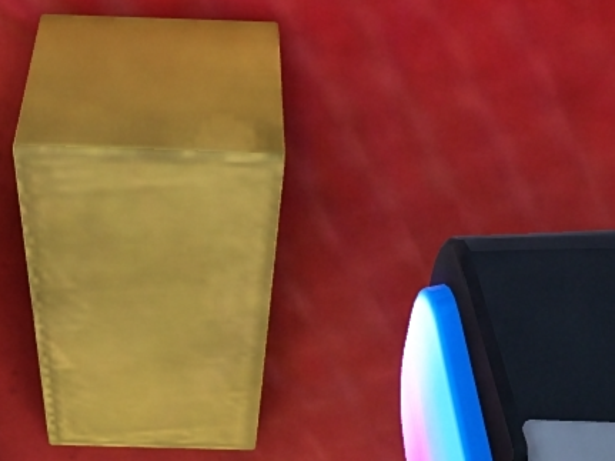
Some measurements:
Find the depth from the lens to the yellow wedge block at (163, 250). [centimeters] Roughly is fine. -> 14 cm or so.
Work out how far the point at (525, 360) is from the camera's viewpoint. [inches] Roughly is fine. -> Looks like 3 in.
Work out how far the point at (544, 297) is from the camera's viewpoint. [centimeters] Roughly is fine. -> I'd estimate 8 cm.
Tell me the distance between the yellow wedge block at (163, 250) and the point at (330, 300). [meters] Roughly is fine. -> 0.03 m
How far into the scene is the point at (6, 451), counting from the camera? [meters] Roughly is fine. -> Depth: 0.17 m.
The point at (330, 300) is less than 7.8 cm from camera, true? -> Nope.
